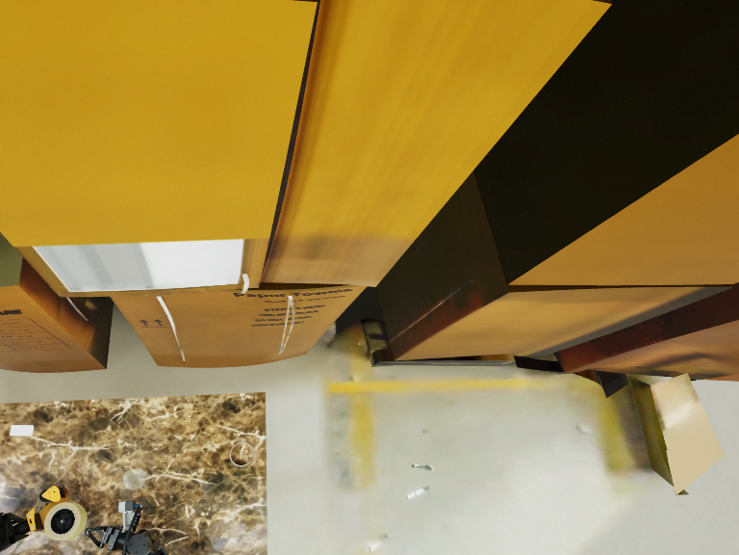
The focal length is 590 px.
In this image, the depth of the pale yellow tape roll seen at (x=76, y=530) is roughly 182cm.
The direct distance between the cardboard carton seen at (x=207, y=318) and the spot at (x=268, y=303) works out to 28cm.
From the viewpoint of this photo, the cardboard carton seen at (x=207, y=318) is 200cm away.
